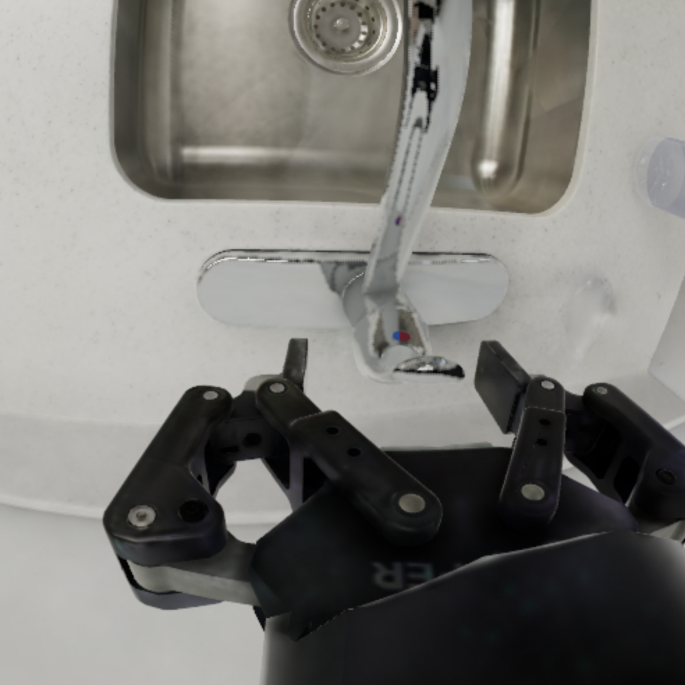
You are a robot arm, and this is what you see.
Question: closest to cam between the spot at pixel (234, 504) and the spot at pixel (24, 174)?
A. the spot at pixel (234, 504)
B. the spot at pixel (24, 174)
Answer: B

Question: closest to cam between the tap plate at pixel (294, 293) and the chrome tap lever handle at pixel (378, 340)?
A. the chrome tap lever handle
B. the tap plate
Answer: A

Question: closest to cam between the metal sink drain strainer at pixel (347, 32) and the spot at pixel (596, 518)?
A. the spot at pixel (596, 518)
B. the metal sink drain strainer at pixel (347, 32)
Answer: A

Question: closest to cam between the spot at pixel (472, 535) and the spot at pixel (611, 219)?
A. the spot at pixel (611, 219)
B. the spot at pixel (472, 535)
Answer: B

